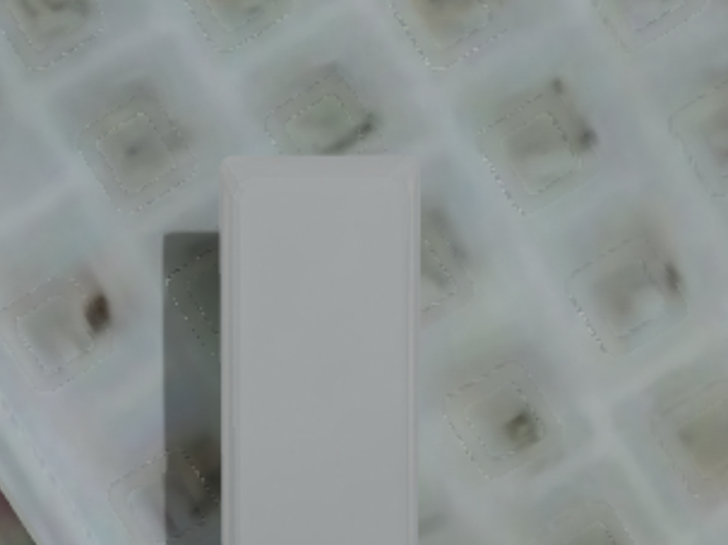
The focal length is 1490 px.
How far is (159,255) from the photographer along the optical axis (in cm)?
17.3

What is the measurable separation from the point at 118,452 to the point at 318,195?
0.237ft

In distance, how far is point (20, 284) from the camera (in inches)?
6.85

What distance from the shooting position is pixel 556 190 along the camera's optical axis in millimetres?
170

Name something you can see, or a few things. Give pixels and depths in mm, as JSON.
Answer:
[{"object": "white spacebar keycap", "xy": [318, 541], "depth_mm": 119}]

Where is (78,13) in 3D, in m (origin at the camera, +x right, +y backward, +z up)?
(-0.033, -0.170, 0.030)

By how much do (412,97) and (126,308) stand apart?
4.2 centimetres

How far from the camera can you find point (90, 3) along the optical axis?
6.56 inches

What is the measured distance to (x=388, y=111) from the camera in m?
0.171

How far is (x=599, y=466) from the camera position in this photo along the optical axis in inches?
6.97

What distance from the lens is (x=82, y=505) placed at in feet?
0.583

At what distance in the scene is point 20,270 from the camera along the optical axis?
0.570 feet

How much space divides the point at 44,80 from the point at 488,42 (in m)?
0.052

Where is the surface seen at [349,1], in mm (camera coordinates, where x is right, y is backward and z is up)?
(-2, -169, 31)

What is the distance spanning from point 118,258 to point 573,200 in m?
0.053
